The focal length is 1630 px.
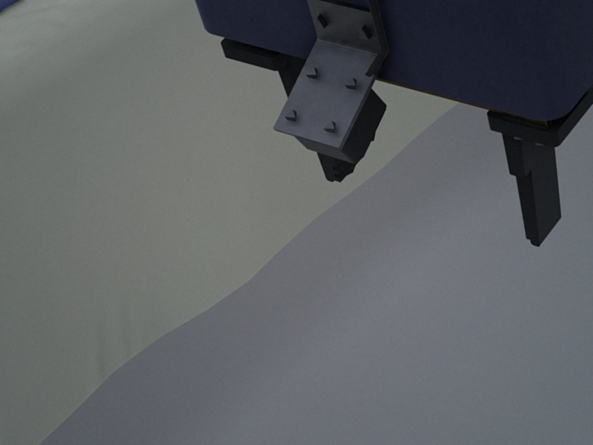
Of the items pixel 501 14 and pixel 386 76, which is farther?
pixel 386 76

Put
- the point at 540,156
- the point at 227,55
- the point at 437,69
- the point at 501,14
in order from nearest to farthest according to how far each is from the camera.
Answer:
the point at 501,14 < the point at 437,69 < the point at 540,156 < the point at 227,55

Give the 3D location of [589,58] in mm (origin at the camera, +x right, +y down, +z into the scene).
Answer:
(91, -51, 506)

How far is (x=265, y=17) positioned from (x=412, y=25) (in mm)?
65

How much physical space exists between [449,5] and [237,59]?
0.118 metres

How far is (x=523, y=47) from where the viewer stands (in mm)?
487

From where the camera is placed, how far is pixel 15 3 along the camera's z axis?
3.404 ft

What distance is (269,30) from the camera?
55.9 cm

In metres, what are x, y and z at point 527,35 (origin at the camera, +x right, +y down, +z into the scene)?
(0.069, -0.055, 0.483)

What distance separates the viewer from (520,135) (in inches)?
20.60

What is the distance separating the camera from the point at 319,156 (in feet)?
2.040

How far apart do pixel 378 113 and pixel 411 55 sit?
0.98 inches

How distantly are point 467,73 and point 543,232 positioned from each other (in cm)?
8.8

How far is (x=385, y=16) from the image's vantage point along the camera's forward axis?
20.33 inches

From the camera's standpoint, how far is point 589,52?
506mm

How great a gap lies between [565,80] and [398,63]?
0.192 ft

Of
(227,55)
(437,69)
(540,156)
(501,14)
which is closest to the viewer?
(501,14)

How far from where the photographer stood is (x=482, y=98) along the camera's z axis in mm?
515

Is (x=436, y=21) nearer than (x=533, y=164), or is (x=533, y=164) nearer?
(x=436, y=21)

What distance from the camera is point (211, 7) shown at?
1.871 ft

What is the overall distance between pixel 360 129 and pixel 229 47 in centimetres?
8.1

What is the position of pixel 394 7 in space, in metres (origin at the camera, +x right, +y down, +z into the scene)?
(0.031, -0.067, 0.511)

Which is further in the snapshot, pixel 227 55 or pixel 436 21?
pixel 227 55
